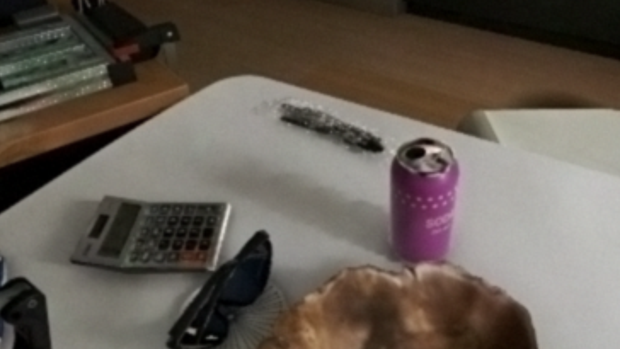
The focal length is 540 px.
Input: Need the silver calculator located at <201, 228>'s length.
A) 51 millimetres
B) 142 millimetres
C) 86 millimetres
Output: B)
